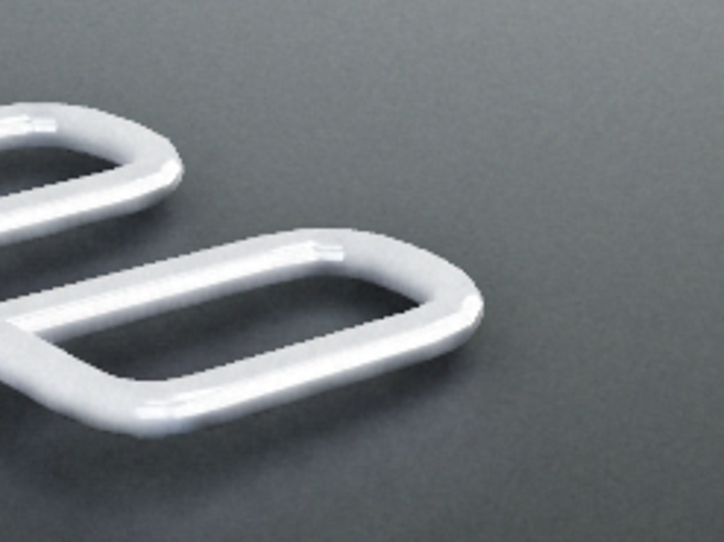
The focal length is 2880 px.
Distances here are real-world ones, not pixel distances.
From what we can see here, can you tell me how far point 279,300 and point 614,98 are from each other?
0.279ft

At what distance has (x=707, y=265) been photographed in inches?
13.67

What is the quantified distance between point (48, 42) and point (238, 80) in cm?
2.9

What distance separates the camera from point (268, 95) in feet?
1.28

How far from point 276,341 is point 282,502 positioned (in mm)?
37

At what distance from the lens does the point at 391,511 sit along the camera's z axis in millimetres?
287

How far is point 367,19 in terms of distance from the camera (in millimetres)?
422

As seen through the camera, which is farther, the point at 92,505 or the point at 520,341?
the point at 520,341

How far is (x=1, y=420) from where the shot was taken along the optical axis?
11.78 inches

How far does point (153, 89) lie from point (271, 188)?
0.04m

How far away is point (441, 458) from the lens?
0.976 ft

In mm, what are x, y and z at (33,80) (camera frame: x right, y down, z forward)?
(-44, -26, 391)

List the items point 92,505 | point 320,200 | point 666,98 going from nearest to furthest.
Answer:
point 92,505, point 320,200, point 666,98

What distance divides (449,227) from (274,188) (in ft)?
0.08

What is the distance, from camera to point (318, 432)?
0.988 ft

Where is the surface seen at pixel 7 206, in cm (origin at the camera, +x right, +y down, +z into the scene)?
(-4.1, -0.7, 33.1)

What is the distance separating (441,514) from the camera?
11.28 inches

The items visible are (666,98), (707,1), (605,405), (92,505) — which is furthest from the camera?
(707,1)

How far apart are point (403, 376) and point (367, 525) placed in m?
0.03

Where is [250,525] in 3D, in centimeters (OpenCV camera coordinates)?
(-1.1, 2.5, 28.2)

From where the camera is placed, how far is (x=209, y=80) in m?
0.40

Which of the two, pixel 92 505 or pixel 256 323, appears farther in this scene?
pixel 256 323
